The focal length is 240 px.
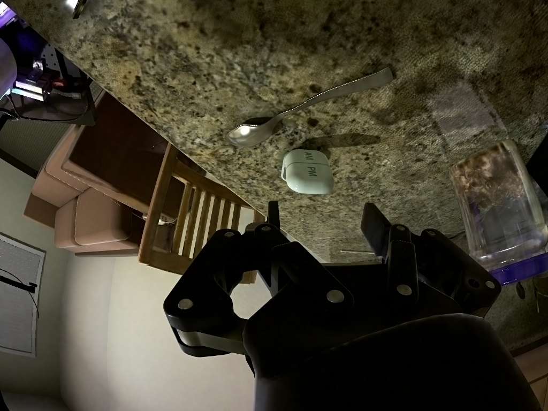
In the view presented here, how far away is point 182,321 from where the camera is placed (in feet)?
0.218

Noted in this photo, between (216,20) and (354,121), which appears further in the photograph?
(354,121)

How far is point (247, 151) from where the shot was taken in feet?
0.856

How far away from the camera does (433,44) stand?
12.2 cm

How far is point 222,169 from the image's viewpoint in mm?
296

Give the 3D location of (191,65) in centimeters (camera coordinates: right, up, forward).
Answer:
(-6.4, 11.0, 15.6)

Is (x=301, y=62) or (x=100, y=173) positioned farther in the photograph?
(x=100, y=173)

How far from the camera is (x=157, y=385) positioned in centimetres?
98.0

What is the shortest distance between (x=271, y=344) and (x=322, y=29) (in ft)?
0.584

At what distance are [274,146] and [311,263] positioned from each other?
188 millimetres

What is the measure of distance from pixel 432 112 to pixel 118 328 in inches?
76.25

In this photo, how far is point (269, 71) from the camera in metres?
0.166

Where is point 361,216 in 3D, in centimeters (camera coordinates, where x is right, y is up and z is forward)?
(16.6, -2.1, 43.1)

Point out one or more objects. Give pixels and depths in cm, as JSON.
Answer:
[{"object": "small white plastic pill box", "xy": [297, 175], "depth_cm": 20.4}, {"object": "clear jar", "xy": [497, 206], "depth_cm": 19.0}, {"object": "wooden chair", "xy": [174, 266], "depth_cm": 70.3}, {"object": "metal spoon", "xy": [249, 131], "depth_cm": 21.3}]

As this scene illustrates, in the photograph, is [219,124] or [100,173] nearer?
[219,124]

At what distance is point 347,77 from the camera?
0.167 m

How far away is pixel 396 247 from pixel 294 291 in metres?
0.050

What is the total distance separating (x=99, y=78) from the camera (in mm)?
151
